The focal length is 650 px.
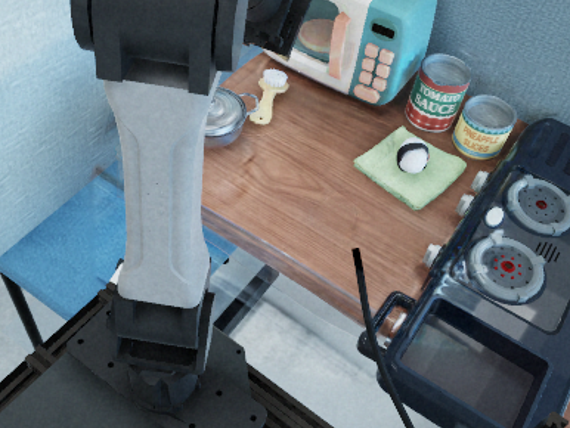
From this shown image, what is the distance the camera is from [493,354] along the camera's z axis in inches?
26.90

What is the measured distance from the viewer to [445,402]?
616 millimetres

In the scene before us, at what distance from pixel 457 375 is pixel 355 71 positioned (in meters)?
0.432

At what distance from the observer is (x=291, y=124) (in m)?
0.884

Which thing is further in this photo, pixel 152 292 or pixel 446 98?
pixel 446 98

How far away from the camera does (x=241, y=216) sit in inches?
30.67

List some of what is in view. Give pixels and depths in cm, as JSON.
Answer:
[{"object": "black toy stove", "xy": [547, 298], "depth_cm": 70.2}, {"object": "green cloth", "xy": [380, 166], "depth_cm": 84.1}, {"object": "yellow pineapple can", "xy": [468, 136], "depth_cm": 85.4}, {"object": "yellow brush", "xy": [273, 78], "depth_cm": 89.6}, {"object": "tomato sauce can", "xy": [443, 87], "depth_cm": 83.9}]

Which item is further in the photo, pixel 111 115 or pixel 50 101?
pixel 111 115

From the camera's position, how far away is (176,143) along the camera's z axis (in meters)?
0.404

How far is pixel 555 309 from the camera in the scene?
0.695m

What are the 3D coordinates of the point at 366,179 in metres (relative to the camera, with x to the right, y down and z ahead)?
(0.104, -0.044, 0.836)

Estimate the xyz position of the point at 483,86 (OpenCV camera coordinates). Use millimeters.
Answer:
(285, -184, 945)

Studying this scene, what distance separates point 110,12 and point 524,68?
2.273 feet

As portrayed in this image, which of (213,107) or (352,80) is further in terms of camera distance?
(352,80)

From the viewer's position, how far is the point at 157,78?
0.381 meters

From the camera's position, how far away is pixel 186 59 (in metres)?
0.366

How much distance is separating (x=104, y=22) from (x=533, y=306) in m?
0.537

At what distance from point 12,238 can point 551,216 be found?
74.6 cm
